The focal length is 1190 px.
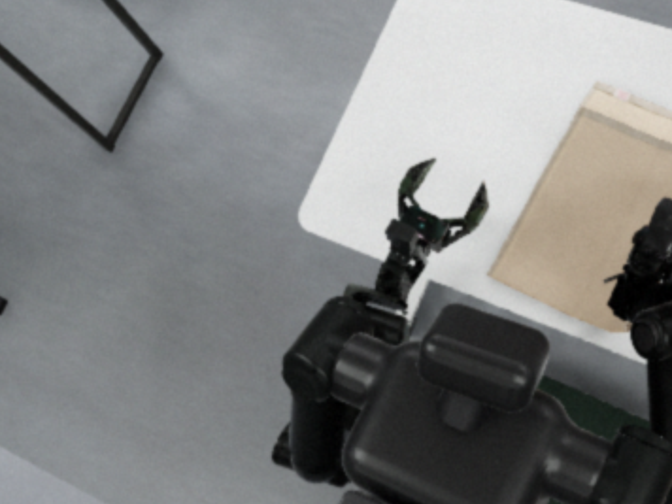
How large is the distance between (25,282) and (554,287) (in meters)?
1.746

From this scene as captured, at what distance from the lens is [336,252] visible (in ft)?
10.305

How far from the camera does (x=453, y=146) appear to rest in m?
2.291

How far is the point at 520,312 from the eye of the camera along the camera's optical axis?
217.7 cm

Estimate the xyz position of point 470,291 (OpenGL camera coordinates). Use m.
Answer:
(0.247, -0.073, -2.209)

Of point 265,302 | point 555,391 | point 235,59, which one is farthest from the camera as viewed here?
point 235,59

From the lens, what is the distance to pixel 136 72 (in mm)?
3447

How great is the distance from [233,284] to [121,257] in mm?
347

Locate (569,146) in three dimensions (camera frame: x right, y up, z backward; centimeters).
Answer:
(42.6, 19.4, -222.6)

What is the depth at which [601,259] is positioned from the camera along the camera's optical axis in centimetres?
215.9

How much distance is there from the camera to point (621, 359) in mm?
2890

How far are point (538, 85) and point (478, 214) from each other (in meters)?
0.350

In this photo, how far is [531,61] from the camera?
7.543 ft

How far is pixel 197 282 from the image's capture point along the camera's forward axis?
10.549 feet

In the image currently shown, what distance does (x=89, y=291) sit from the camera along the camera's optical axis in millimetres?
3288

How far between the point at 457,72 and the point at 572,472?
3.347 feet

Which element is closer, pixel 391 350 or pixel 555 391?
pixel 391 350

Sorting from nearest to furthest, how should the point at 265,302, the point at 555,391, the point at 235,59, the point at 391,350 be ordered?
the point at 391,350
the point at 555,391
the point at 265,302
the point at 235,59

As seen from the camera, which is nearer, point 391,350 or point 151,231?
point 391,350

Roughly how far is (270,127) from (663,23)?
1053mm

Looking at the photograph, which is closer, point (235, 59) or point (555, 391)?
point (555, 391)

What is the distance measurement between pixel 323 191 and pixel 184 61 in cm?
124.1

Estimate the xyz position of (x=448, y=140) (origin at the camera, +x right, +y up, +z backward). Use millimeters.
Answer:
(213, 213, -2297)
